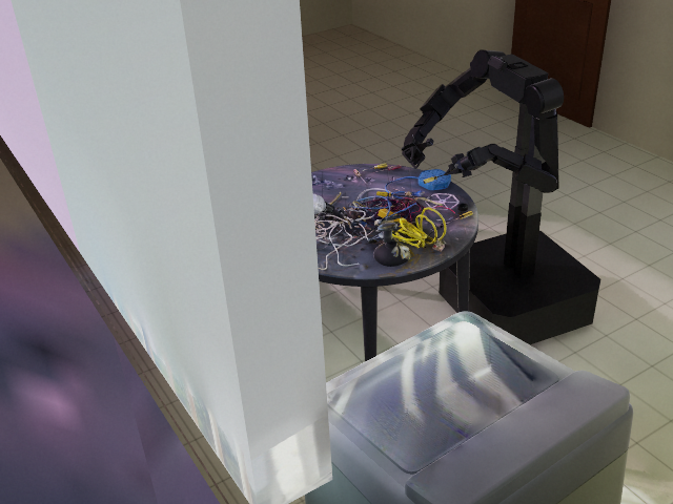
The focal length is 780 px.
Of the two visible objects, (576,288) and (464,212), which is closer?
(464,212)

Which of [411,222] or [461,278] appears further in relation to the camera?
[461,278]

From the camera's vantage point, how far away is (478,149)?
10.531ft

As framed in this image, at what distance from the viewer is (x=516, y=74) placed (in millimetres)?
3116

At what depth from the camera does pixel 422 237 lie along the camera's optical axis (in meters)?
3.068

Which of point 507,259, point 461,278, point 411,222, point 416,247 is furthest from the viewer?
point 507,259

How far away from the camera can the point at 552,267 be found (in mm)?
3806

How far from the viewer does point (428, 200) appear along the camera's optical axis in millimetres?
3418

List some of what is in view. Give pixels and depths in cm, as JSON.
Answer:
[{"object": "yellow extension cord coil", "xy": [420, 240], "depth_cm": 308.9}]

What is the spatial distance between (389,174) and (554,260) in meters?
0.948

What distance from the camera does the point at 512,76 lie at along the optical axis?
10.315 feet

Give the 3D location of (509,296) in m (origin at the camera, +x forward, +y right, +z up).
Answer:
(3.626, 0.809, -0.209)

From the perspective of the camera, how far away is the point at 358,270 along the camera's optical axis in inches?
118.82

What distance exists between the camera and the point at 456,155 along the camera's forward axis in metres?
3.272

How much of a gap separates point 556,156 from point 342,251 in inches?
37.51

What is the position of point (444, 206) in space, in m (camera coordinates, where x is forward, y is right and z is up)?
(3.393, 0.472, 0.200)

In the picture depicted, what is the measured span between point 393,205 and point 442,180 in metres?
0.279

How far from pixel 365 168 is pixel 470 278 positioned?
738 millimetres
